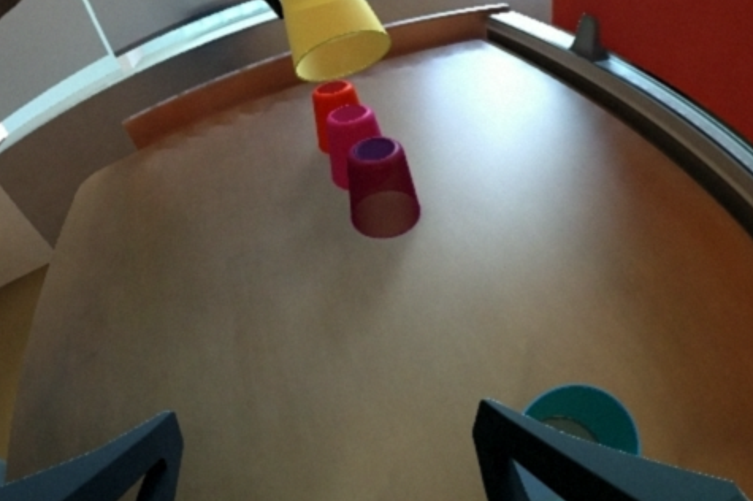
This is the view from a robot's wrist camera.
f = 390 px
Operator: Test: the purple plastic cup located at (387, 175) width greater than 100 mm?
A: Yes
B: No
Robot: B
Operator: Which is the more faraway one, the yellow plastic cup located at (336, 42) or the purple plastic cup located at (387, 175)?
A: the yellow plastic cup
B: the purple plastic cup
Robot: B
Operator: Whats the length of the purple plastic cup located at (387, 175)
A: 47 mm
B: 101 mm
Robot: B
